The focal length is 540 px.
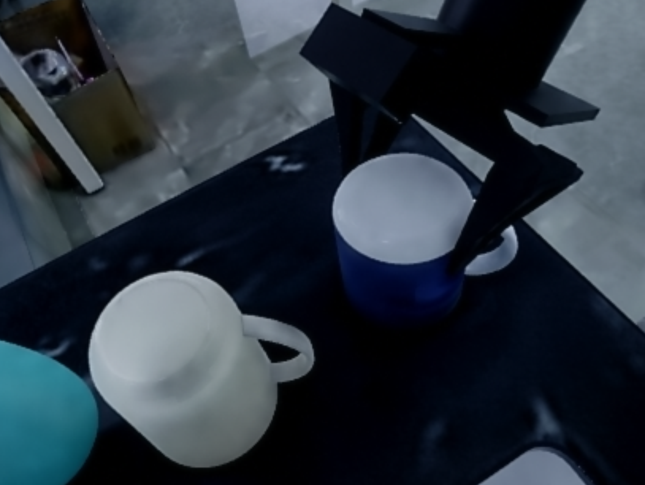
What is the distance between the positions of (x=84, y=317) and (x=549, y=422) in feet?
1.02

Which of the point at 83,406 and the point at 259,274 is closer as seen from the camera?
the point at 83,406

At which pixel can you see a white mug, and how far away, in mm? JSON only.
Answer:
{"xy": [156, 335], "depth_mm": 263}

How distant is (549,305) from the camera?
0.35 meters

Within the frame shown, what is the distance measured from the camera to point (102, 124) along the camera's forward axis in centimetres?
149.5

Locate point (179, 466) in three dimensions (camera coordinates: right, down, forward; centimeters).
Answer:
(-8.5, 13.4, 32.1)

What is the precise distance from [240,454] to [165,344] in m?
0.10

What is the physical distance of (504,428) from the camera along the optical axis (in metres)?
0.32

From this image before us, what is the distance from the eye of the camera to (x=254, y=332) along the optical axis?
0.28 meters

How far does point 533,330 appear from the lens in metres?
0.35

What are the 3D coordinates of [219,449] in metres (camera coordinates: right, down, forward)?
(-0.058, 0.115, 0.300)

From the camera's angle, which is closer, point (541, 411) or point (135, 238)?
point (541, 411)

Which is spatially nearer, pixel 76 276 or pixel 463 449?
pixel 463 449

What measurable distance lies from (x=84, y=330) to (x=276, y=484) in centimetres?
17.4

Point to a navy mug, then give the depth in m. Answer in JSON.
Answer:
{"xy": [404, 262], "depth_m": 0.280}

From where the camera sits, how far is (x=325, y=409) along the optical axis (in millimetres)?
331

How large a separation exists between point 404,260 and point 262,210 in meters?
0.17

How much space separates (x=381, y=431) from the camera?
12.65 inches

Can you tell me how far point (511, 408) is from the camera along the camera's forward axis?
1.056 feet
